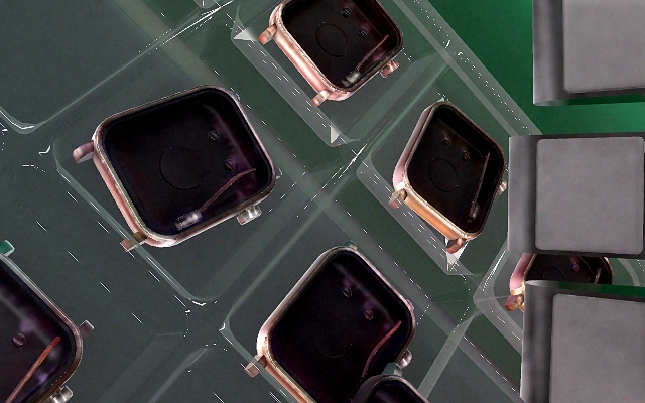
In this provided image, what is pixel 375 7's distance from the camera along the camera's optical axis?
0.23m

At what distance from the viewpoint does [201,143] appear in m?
0.19

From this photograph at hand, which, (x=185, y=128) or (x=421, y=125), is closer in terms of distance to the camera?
(x=185, y=128)

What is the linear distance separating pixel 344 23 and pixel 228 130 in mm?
67

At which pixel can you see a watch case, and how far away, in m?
(187, 183), 0.180 m

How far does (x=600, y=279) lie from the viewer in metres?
0.25

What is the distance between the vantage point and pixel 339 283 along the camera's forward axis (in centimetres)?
19.4

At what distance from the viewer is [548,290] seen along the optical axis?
0.505 ft

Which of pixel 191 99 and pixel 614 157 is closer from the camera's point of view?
pixel 614 157

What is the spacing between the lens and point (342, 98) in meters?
0.21

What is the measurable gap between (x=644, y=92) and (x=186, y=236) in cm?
11.3

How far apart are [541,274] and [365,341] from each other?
8.3 cm

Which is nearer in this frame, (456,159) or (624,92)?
(624,92)

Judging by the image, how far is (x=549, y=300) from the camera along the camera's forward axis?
0.505ft

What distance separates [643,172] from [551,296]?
0.04 m

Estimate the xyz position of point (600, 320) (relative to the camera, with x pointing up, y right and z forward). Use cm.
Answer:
(-2.7, 6.2, 14.6)

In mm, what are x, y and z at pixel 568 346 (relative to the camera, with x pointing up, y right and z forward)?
(-33, 56, 149)

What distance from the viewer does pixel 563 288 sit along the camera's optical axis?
0.502 ft
